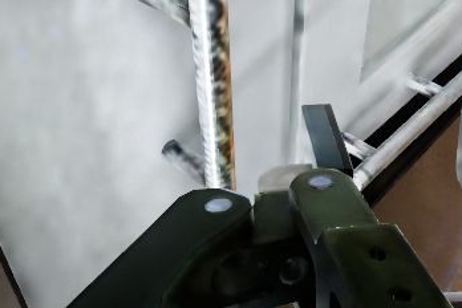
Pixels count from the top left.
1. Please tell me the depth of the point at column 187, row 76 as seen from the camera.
roughly 272mm
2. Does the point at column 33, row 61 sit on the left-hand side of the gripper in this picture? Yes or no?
yes
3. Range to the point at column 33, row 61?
roughly 209mm
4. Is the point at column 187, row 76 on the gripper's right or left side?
left
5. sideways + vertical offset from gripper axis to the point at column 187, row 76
60mm left / 23mm down
